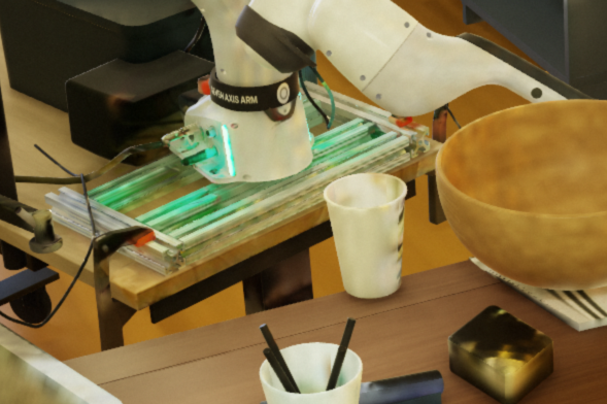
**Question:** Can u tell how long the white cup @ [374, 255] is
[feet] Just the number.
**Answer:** 0.4

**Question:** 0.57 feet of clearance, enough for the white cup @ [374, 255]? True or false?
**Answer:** True.

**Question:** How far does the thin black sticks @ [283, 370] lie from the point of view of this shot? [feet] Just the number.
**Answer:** 7.2

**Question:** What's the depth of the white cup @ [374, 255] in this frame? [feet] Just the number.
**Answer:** 8.2

